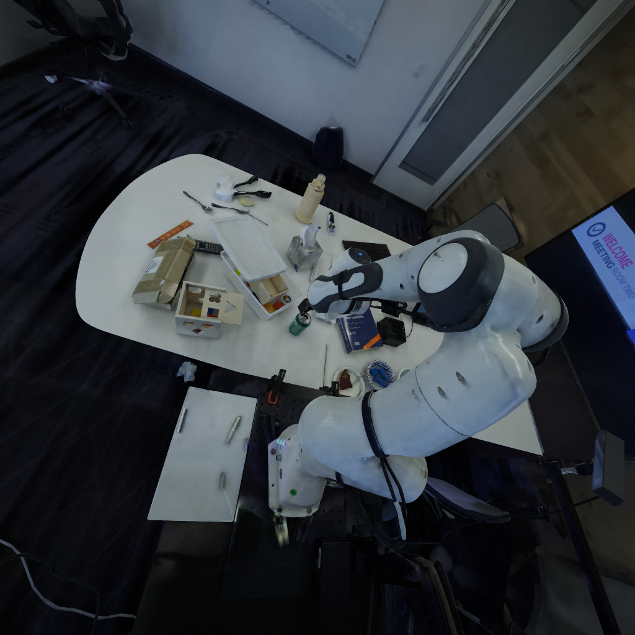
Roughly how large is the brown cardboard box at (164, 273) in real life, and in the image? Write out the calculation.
True size: about 27.7 cm
Edges: (150, 305), (180, 237)
Size in the image = sqrt((180 - 150)^2 + (305 - 237)^2) = 74 px
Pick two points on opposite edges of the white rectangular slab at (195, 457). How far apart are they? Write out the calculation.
True size: about 19.4 cm
Edges: (167, 452), (243, 467)
Size in the image = sqrt((243 - 167)^2 + (467 - 452)^2) = 77 px
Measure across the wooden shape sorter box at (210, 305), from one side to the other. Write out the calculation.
True size: about 19.2 cm
Edges: (204, 337), (214, 286)
Size in the image = sqrt((214 - 204)^2 + (337 - 286)^2) = 52 px
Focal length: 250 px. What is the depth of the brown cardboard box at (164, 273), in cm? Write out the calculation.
Depth = focal length * true size / size in the image = 250 * 27.7 / 74 = 93.6 cm
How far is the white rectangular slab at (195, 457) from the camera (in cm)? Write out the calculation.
Depth = focal length * true size / size in the image = 250 * 19.4 / 77 = 63.0 cm
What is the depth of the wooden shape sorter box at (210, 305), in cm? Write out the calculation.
Depth = focal length * true size / size in the image = 250 * 19.2 / 52 = 92.3 cm
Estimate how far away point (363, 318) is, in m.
1.247
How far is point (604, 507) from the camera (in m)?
1.339
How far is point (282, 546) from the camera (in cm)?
62.0
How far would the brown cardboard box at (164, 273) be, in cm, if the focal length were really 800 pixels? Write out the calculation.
Depth = focal length * true size / size in the image = 800 * 27.7 / 74 = 299.5 cm
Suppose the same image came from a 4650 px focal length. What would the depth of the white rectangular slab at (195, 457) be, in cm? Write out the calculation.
Depth = focal length * true size / size in the image = 4650 * 19.4 / 77 = 1171.6 cm
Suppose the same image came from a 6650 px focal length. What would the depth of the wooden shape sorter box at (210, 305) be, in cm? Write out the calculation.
Depth = focal length * true size / size in the image = 6650 * 19.2 / 52 = 2455.4 cm
